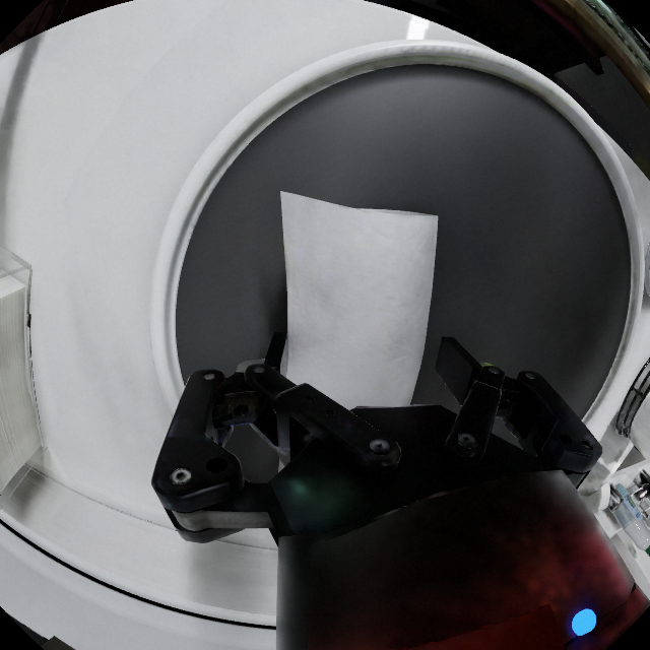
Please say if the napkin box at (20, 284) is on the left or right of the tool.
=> left
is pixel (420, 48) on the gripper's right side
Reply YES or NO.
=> YES
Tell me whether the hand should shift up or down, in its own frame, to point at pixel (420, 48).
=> up
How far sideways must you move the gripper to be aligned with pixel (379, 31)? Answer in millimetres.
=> right 17 millimetres
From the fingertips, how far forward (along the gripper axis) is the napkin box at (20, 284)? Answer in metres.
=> roughly 0.019 metres
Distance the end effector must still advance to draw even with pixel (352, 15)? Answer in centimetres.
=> roughly 4.0 centimetres
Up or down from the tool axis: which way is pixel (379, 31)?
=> up
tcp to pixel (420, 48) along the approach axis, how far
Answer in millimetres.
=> roughly 8 millimetres
